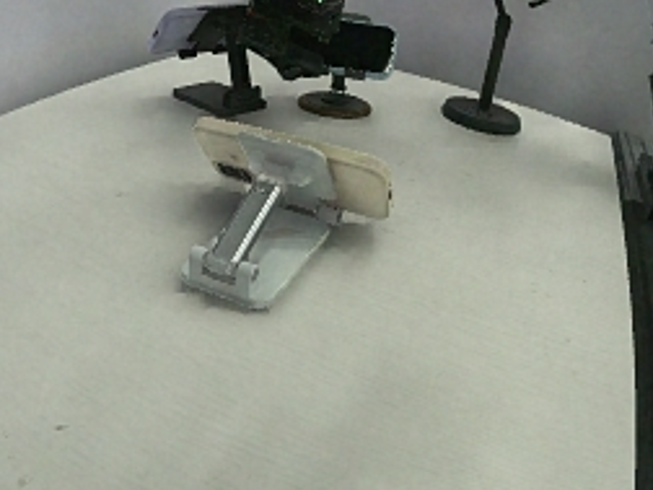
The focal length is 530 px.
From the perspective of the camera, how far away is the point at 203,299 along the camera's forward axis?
31.9 centimetres

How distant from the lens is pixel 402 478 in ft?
0.74

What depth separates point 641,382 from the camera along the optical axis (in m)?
0.30

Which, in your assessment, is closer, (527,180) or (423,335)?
(423,335)

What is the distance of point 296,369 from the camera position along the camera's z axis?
0.914 ft

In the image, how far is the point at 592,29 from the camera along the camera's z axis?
2.562 feet

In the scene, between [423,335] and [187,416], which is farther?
[423,335]

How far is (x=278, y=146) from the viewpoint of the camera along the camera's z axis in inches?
13.25

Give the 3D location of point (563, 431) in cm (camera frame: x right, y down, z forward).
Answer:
(12.8, 10.0, 25.5)

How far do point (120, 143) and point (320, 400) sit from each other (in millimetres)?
371

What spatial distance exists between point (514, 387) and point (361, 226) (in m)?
0.18

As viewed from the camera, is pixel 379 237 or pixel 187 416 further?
pixel 379 237

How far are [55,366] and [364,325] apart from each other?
180 mm

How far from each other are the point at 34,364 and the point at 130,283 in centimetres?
8.6

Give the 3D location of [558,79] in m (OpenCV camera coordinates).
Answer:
(0.406, -0.300, 0.848)

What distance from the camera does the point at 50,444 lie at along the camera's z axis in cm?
21.5

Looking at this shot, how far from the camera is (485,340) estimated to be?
12.36 inches

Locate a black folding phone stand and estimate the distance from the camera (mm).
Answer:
(216, 94), 637 mm
